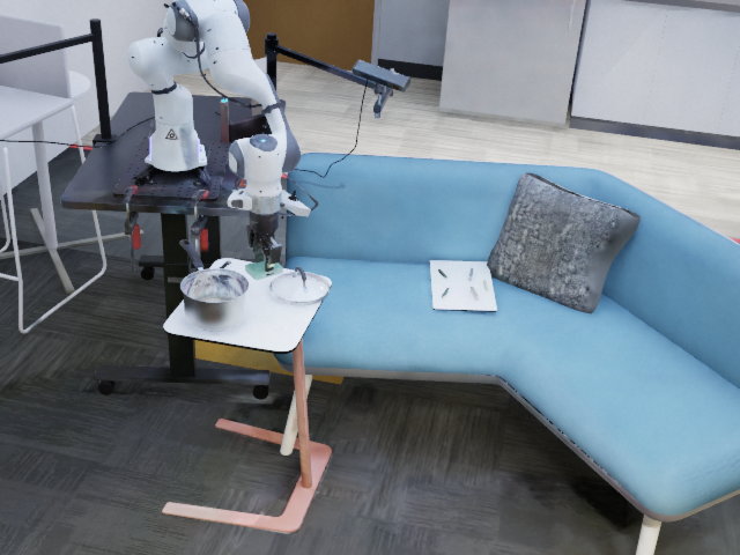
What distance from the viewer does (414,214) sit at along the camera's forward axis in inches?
120.74

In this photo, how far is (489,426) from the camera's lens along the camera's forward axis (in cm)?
313.2

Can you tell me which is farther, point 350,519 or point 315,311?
point 350,519

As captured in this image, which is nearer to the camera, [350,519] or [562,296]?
[350,519]

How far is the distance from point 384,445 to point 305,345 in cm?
50.5

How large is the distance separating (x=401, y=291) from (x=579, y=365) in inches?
24.23

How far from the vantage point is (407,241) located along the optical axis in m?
3.107

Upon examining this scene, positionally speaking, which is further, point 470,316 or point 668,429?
point 470,316

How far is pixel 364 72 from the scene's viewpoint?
2.548 metres

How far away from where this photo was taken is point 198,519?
8.787 feet

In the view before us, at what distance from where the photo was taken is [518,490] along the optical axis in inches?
112.81

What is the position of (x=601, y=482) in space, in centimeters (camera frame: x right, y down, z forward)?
(72.6, 64.3, 292.1)

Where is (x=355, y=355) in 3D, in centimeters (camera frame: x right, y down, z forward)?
(-4.2, 22.8, 272.6)

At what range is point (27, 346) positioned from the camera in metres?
3.368

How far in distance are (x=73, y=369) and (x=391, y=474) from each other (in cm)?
120.1

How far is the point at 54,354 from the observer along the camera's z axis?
3.336 metres

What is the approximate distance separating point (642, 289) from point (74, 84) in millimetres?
2284

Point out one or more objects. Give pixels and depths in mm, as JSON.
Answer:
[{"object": "thin white square", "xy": [454, 283], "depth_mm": 2999}, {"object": "glass pot lid", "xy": [298, 291], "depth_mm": 2558}, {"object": "green sponge", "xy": [257, 267], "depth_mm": 2388}, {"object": "dark grey pillow", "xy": [546, 251], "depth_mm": 2950}, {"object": "silver pot", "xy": [212, 308], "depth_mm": 2356}]
